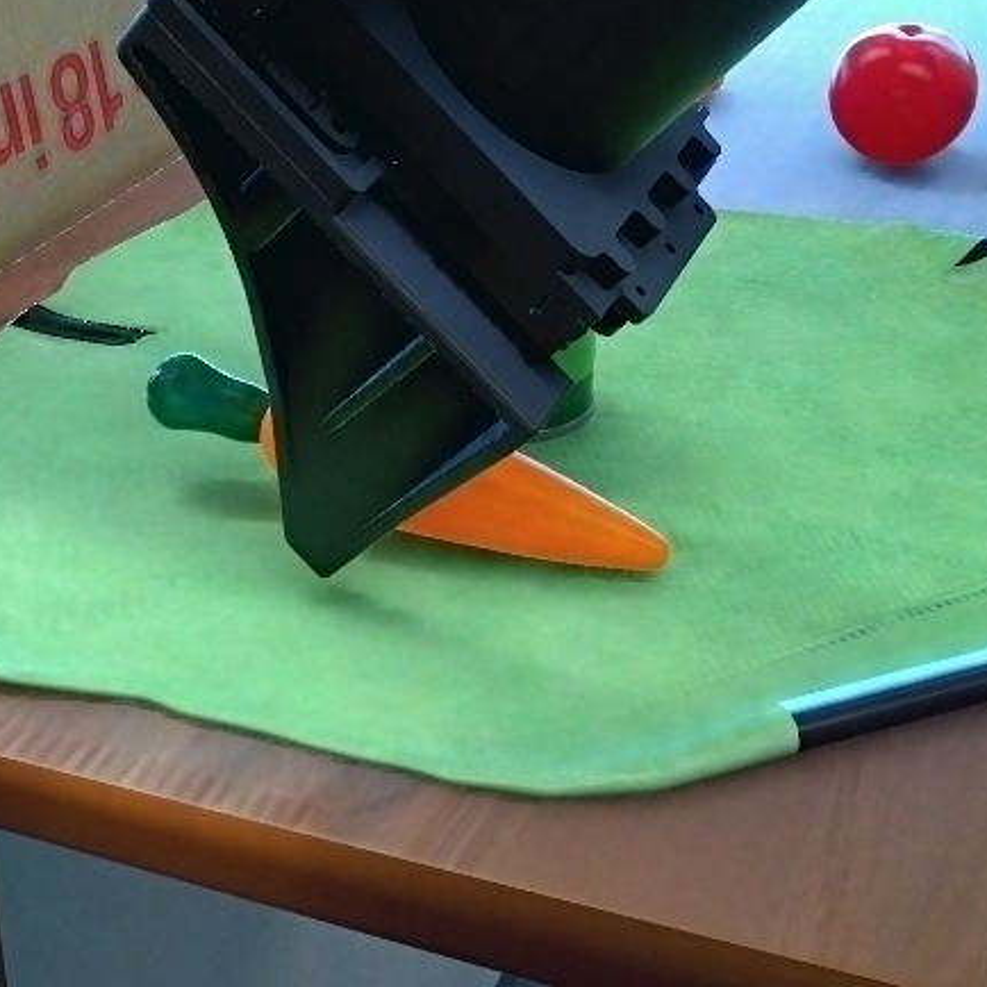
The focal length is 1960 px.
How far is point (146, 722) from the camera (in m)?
0.367
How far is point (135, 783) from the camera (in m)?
0.350
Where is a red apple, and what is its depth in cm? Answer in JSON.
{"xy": [910, 105], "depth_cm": 60.2}
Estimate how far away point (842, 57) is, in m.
0.621
